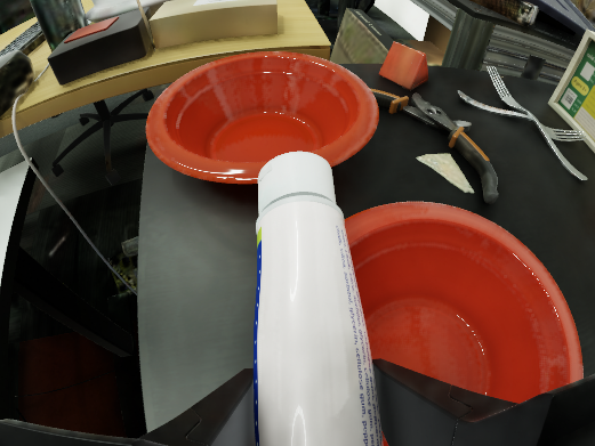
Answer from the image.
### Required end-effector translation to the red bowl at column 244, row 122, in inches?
2 left / 5 up / 8 forward

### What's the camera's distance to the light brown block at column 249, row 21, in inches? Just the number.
12

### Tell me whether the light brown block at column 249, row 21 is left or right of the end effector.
left

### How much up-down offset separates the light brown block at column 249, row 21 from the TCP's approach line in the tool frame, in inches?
11 up

